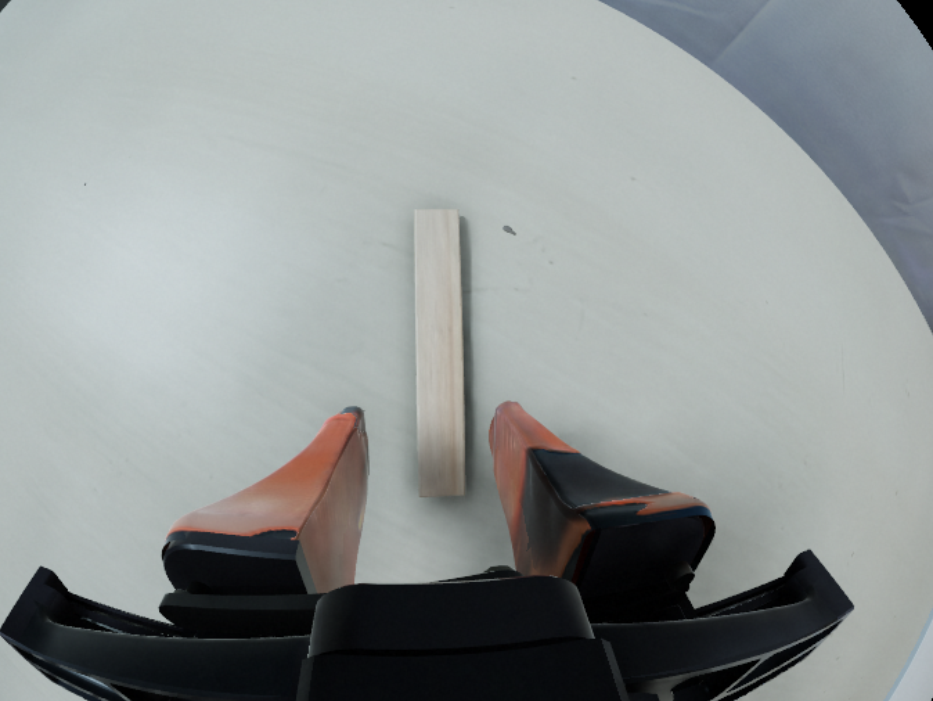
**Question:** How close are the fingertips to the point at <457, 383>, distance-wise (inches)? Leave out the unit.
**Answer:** 1.1

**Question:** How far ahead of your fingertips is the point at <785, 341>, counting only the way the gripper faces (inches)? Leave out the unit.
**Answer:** 1.6

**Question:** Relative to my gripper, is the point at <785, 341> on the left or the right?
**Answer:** right

